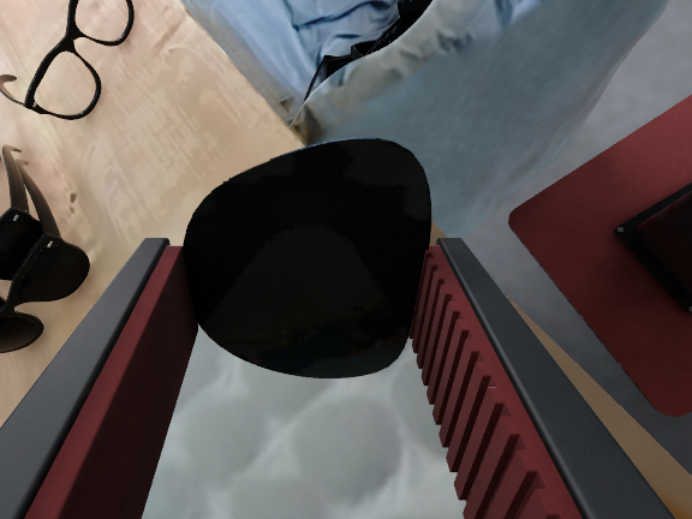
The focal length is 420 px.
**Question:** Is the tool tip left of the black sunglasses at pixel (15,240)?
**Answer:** No.

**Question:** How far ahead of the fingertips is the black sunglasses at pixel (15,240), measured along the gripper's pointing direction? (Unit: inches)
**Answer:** 9.2

